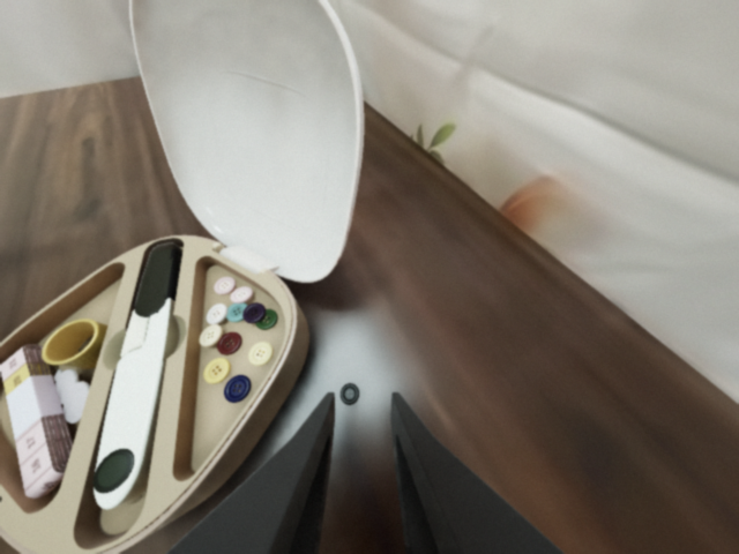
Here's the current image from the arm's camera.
Operator: depth of the yellow button at (216, 364)
A: 217 mm
B: 104 mm
Robot: B
Operator: depth of the white thread snips at (133, 471)
A: 50 mm
B: 78 mm
C: 120 mm
D: 186 mm
Robot: B
Operator: depth of the yellow ring thimble at (62, 347)
A: 187 mm
B: 101 mm
Robot: B
